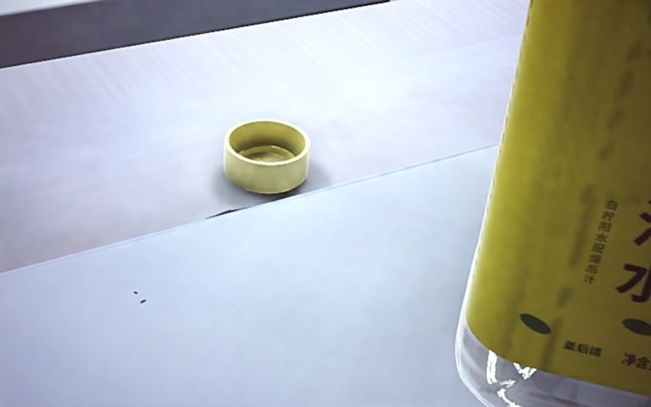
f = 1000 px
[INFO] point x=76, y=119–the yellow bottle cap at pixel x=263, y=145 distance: 75 mm
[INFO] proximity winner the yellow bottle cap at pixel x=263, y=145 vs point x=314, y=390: point x=314, y=390
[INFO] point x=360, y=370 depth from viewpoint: 215 mm
